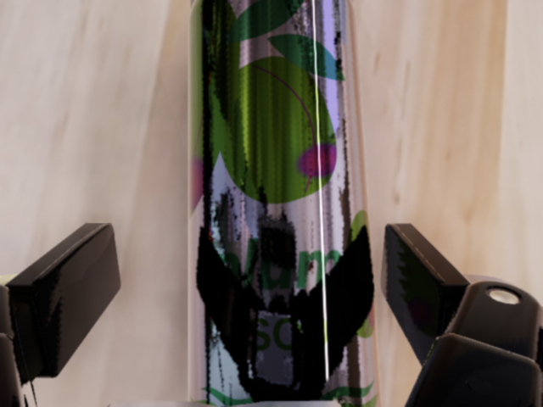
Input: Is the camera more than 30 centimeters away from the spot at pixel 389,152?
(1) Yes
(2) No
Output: 2
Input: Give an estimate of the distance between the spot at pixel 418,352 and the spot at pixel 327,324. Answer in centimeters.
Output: 2.0 centimeters
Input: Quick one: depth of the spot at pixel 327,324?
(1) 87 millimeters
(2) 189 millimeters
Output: 1
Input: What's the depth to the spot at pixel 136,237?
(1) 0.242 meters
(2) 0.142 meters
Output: 2
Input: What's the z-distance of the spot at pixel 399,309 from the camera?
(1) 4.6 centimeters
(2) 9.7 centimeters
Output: 2
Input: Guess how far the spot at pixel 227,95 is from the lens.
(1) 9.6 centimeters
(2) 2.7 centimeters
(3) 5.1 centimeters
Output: 1
